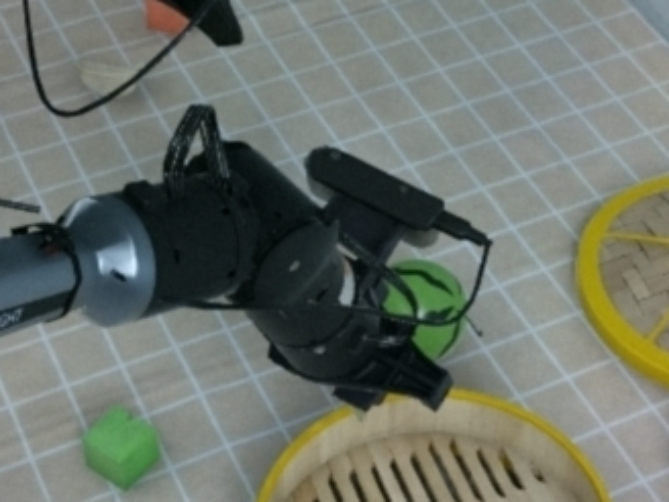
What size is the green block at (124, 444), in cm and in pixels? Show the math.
Physical size ≈ 4.7 cm
Edges: (96, 473), (146, 422)
Size in pixels = sqrt((146 - 96)^2 + (473 - 422)^2) = 71 px
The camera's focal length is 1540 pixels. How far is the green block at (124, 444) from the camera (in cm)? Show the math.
Distance from the camera = focal length * physical size / size in pixels = 1540 * 4.7 / 71 = 101.9 cm
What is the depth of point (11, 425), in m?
1.024
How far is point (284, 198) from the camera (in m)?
0.701
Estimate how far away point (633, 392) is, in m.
1.059
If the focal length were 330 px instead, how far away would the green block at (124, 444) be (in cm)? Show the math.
Distance from the camera = focal length * physical size / size in pixels = 330 * 4.7 / 71 = 21.8 cm
